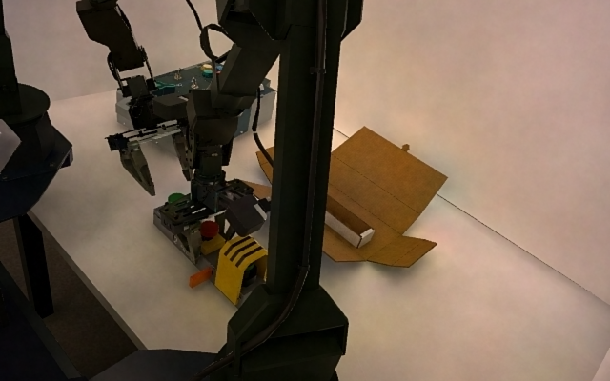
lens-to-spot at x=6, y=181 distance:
68.1 cm
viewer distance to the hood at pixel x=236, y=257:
67.4 cm
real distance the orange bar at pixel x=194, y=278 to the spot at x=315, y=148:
43.7 cm
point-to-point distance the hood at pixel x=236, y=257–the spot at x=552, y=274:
67.2 cm
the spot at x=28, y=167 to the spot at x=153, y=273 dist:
25.0 cm
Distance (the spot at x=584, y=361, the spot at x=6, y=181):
96.1 cm
